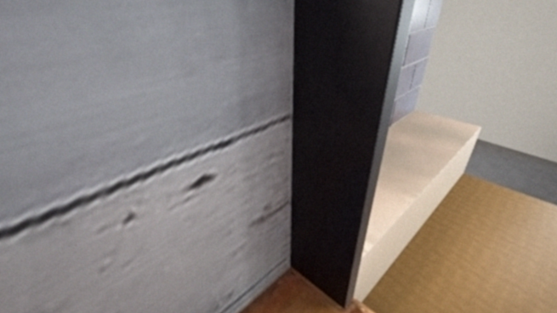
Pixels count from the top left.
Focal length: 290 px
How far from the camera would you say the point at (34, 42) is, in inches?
Close to 2.7 in.
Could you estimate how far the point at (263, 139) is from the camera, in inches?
5.6 in from the camera.
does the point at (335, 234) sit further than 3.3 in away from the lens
Yep.
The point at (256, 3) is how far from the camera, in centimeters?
It's about 11.1 cm away.
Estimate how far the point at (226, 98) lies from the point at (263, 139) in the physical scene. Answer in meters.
About 0.032 m, straight-line.
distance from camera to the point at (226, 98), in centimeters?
About 11.7 cm from the camera.
